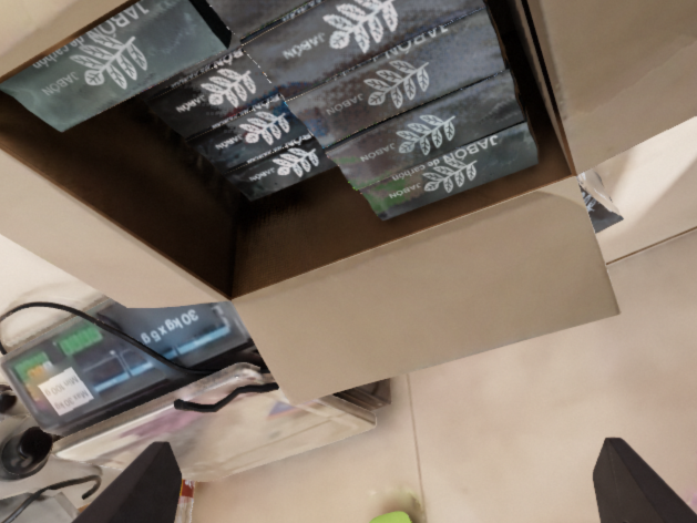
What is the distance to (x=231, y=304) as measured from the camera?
55.8cm

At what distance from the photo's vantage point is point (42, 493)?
74.4cm

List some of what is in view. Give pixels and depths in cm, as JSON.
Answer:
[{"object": "black soap bar", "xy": [209, 100], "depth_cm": 34.3}]

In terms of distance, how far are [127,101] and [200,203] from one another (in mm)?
76

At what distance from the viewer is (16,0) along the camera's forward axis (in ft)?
0.70

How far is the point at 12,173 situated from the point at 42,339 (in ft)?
1.45

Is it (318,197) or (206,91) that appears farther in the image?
(318,197)

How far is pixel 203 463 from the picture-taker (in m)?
0.78

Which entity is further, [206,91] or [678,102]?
[206,91]

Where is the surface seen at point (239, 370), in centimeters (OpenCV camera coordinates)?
(-10.5, 10.7, 55.6)

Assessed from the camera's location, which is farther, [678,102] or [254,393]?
[254,393]

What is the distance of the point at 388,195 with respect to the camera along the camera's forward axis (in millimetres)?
323

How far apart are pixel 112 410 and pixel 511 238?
552 millimetres

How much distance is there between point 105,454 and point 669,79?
28.63 inches

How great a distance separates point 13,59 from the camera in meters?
0.23

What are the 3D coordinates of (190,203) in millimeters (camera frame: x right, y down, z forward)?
(-104, -39, 376)

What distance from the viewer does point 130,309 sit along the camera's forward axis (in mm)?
603

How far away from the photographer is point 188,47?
242 mm
